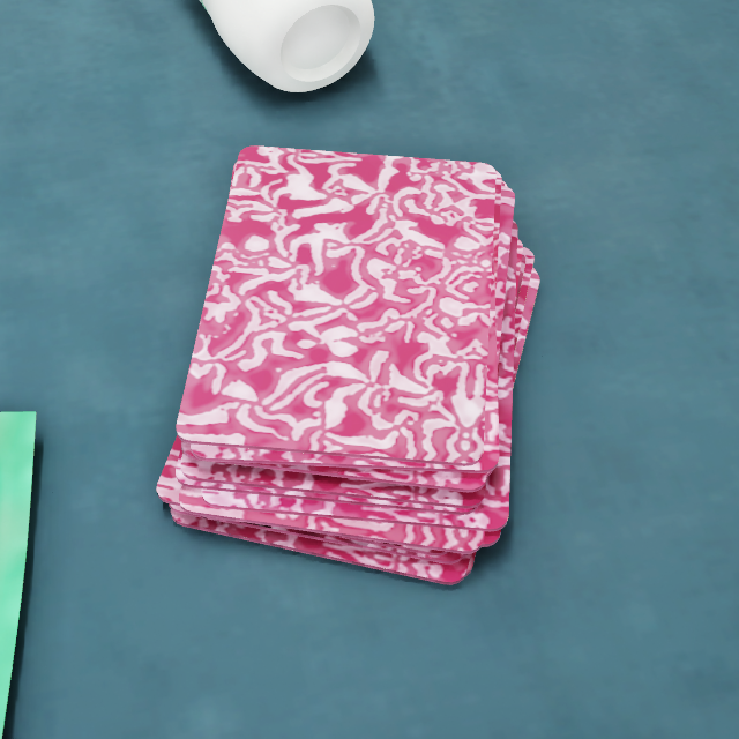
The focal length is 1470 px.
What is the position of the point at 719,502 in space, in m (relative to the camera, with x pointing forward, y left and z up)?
(0.285, -0.068, -0.026)

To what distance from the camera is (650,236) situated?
0.336m

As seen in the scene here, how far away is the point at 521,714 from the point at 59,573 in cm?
8.8

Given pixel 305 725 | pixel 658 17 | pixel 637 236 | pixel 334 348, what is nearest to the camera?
pixel 305 725

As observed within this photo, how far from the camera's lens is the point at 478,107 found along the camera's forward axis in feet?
1.204

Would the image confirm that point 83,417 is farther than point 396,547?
Yes

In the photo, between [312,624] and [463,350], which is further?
[463,350]

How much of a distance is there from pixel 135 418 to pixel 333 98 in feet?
0.369

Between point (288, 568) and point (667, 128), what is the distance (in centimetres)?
15.9

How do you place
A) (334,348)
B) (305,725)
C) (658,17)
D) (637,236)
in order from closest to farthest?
(305,725) < (334,348) < (637,236) < (658,17)

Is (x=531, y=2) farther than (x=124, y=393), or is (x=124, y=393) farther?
(x=531, y=2)

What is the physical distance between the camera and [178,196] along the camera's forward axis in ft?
1.121

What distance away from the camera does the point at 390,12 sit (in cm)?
39.4

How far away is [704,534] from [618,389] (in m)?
0.038

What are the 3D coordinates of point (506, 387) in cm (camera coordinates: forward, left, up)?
(29.3, -2.7, -0.4)

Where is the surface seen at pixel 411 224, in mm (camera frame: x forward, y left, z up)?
(313, -9, 31)

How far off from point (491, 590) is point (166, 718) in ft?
0.207

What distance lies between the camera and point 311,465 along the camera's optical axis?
27.2 centimetres

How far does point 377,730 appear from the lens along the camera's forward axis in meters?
0.251

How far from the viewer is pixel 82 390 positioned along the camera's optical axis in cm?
30.1

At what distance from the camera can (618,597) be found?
270 millimetres

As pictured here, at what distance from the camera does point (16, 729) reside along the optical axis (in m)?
0.249

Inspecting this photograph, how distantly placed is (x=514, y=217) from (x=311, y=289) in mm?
64
